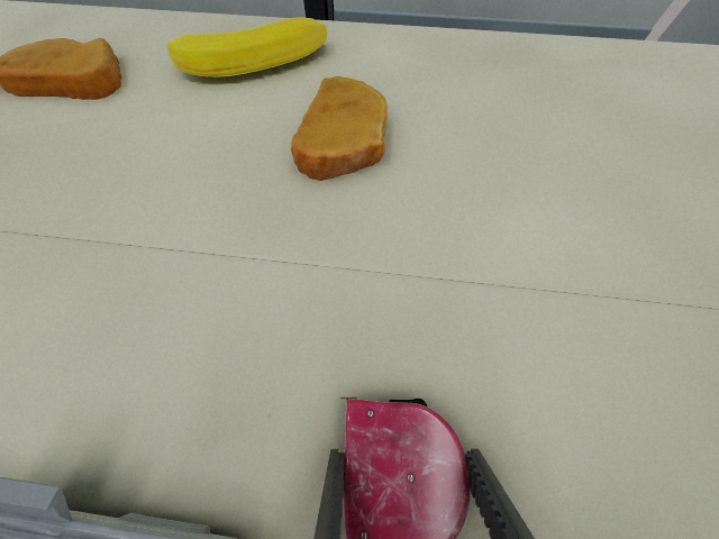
fingers to the brown bread slice at (348, 119) forward along the approach axis	5.5 inches
wrist-cam gripper alignment to the brown bread slice at (348, 119)	left: 1.2 inches; up: 8.4 inches
left-right and up-down from the gripper axis to the yellow banana	left: 5.9 inches; up: 11.8 inches
the yellow banana z distance from camera	11.2 inches
